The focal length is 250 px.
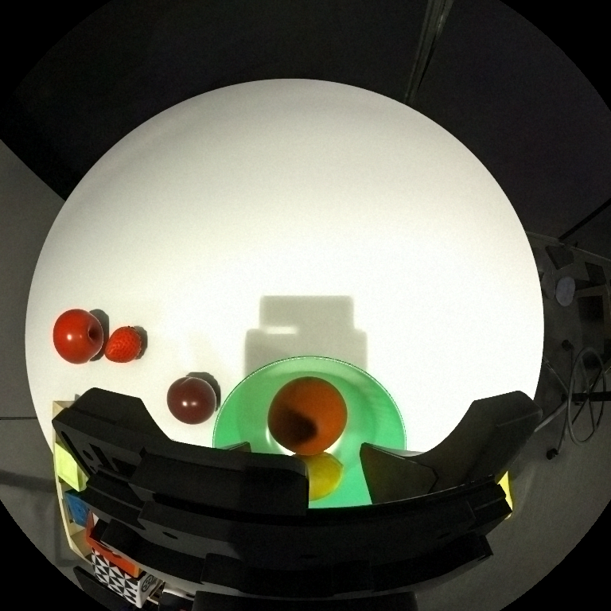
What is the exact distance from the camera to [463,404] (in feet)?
0.799

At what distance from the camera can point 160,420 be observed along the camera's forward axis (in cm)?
24.5

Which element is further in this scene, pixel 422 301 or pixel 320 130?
pixel 320 130

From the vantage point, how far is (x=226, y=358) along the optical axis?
0.266 meters

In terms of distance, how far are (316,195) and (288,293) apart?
150mm

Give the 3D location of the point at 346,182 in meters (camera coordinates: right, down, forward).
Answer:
(0.060, -0.179, 0.331)

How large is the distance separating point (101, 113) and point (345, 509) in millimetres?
1170

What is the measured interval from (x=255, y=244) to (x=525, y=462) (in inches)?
64.49

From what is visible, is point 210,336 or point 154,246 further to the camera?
point 154,246

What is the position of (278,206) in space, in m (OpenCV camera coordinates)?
(-0.036, -0.135, 0.320)

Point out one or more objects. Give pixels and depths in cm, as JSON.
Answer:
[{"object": "toy plum", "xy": [196, 394], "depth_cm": 21.4}, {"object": "orange toy fruit", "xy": [311, 413], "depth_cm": 18.3}, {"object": "red toy strawberry", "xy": [122, 344], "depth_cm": 22.8}, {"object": "red toy apple", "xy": [76, 340], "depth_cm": 21.2}]

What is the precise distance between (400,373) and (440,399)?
62 mm

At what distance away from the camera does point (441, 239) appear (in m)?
0.303

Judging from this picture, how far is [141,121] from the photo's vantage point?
0.600 meters

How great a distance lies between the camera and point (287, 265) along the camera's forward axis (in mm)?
295

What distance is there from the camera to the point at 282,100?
40.6 centimetres

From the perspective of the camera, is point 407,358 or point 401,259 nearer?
point 407,358

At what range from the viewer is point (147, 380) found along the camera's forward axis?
258 millimetres
